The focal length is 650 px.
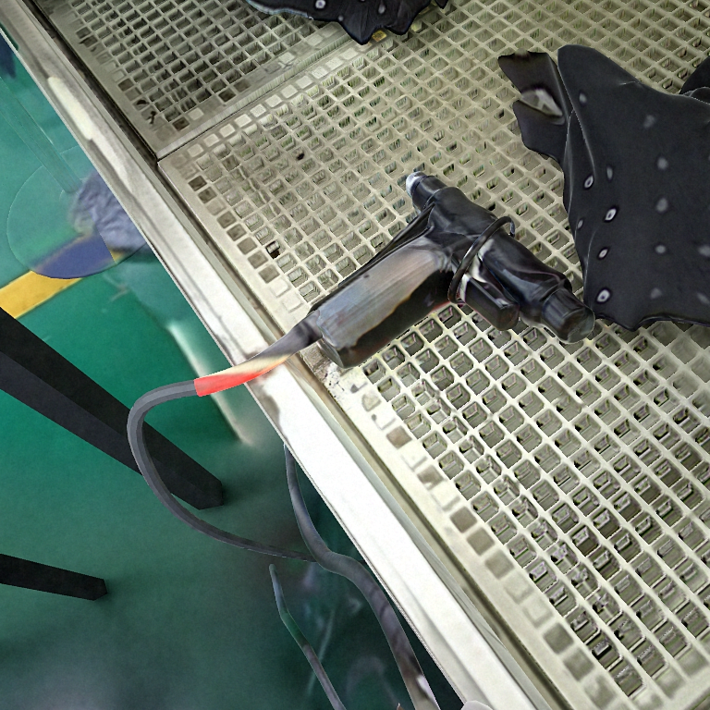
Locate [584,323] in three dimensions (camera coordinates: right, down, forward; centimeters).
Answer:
(11.5, -1.6, 32.6)

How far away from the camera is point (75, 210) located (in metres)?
1.39

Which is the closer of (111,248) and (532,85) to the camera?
(532,85)

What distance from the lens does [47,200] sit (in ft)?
4.70

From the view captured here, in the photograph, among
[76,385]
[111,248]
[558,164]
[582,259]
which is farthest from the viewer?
[111,248]

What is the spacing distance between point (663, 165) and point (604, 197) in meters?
0.03

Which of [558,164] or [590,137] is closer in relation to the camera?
[590,137]

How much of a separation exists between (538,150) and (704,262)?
131 mm

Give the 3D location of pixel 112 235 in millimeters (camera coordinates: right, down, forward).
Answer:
(-512, -253, 1378)

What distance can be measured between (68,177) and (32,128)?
13.3cm

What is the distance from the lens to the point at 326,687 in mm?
550

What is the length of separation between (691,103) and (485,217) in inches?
4.60

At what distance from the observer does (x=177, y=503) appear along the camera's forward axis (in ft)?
1.39

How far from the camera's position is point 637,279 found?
331mm

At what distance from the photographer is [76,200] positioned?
1.39 meters

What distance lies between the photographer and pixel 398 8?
451 millimetres

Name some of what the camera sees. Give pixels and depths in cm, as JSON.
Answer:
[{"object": "grey cable", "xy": [193, 521], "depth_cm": 45.2}]

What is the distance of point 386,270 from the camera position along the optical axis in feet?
1.13
